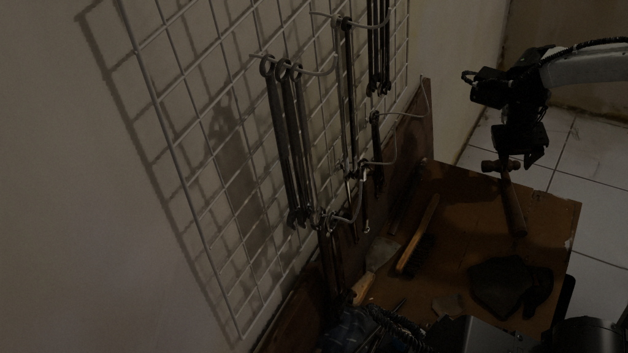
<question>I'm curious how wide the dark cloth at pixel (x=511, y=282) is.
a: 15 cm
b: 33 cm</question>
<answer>a</answer>
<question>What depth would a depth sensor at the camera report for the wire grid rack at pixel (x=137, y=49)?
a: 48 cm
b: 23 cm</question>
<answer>a</answer>
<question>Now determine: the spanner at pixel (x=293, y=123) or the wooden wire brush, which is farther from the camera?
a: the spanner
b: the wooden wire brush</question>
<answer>b</answer>
